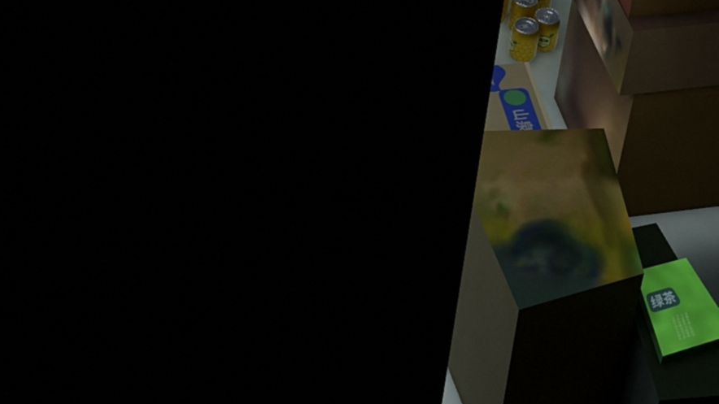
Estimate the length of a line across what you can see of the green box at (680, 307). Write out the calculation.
Actual span ≈ 13.7 cm
Opposite edges: (645, 319), (711, 298)
Apparent span = sqrt((711 - 645)^2 + (319 - 298)^2) = 69 px
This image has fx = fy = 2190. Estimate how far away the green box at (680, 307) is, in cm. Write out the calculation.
Distance from the camera = focal length * actual span / apparent span = 2190 * 13.7 / 69 = 434.8 cm
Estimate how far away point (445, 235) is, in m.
3.128
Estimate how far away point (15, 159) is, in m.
2.844
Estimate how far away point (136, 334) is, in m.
3.137
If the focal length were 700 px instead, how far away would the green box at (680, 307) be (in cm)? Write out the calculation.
Distance from the camera = focal length * actual span / apparent span = 700 * 13.7 / 69 = 139.0 cm
